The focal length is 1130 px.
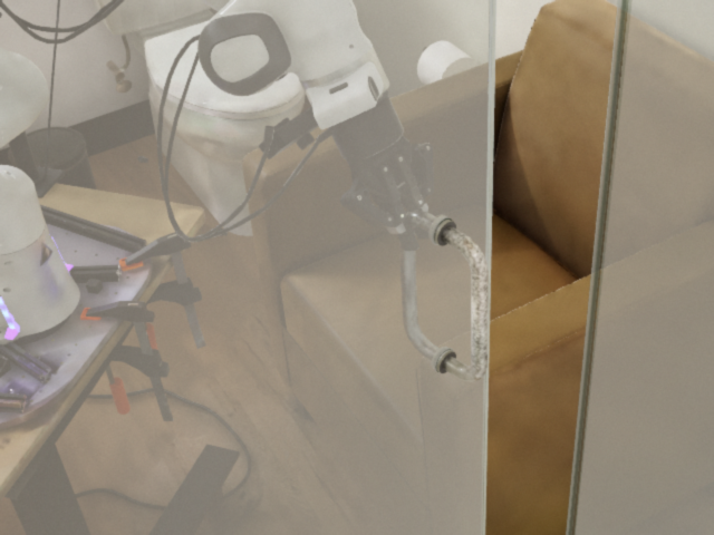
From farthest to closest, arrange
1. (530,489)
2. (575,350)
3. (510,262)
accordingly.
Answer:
(510,262) > (530,489) > (575,350)

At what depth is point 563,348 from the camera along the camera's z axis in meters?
1.732

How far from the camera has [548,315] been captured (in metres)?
1.766

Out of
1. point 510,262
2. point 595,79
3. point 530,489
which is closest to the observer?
point 530,489

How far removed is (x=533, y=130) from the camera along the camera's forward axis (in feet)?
7.321

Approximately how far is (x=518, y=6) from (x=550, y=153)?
487mm

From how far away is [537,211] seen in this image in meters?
2.282

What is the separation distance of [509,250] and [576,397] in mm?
513

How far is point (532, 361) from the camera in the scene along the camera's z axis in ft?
5.613

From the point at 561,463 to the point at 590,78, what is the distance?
71.5cm

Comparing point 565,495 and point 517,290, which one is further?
point 517,290

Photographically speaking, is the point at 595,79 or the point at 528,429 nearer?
the point at 528,429

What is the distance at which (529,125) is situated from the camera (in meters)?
2.242

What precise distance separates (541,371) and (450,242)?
0.568m

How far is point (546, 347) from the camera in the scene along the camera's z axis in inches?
67.54

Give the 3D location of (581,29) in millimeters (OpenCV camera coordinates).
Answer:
(425, -450, 2134)

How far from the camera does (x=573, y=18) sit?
2.163 meters

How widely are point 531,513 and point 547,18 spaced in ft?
3.103

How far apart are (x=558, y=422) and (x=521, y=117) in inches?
27.54

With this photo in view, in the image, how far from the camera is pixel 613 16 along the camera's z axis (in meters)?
2.156

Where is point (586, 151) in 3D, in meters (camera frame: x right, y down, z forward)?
(0.428, -0.218, 2.112)

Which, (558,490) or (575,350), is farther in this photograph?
(558,490)

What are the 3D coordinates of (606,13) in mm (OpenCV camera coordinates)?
(478, -486, 2164)
